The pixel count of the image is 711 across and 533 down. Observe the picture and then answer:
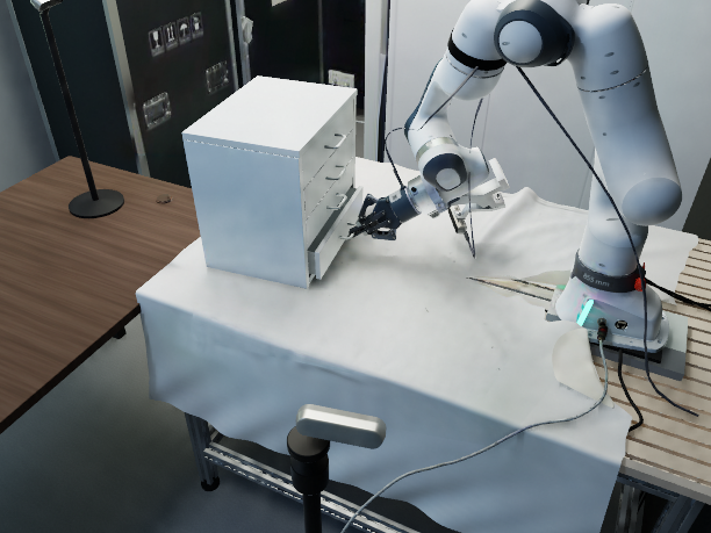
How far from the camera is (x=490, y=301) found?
4.532ft

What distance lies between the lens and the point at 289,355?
49.84 inches

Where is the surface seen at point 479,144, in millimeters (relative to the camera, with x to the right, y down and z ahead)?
(473, -466, 2370)

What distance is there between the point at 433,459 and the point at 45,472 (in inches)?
50.95

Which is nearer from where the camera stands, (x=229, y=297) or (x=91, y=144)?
(x=229, y=297)

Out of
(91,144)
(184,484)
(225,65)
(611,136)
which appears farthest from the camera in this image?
(225,65)

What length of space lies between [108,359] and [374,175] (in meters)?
1.22

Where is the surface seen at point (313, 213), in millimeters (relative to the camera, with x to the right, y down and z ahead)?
(-93, -117, 1353)

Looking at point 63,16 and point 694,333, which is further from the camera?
point 63,16

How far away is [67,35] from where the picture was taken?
7.965ft

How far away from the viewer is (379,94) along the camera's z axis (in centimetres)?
248.8

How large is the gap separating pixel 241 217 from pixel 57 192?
0.79 m

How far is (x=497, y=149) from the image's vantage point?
7.702 feet

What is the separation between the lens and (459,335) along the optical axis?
1.29m

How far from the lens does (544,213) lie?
1.68 meters

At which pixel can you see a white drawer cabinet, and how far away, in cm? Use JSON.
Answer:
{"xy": [260, 189], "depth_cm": 128.4}

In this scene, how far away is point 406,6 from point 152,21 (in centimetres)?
102.8

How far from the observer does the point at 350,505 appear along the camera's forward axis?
1590 millimetres
